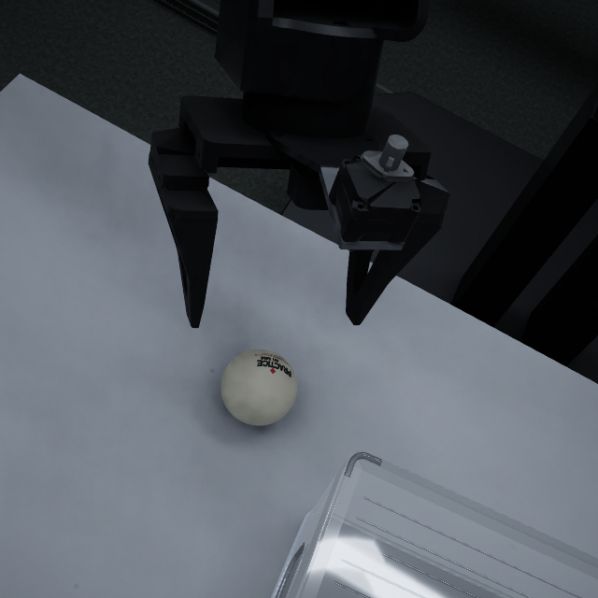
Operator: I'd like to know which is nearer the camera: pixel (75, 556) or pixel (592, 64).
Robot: Pixel (75, 556) is in front.
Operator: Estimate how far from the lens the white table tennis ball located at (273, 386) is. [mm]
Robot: Somewhere near 472 millimeters.
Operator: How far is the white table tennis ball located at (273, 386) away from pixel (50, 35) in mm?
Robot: Looks like 1232 millimeters.
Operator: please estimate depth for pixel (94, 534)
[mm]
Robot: Around 448 millimeters.
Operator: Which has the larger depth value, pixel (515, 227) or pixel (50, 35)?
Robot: The farther one is pixel (50, 35).
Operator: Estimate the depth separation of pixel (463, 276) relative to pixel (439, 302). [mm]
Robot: It's 552 millimeters deeper.
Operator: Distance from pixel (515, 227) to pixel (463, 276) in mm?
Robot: Around 195 millimeters, point to point.
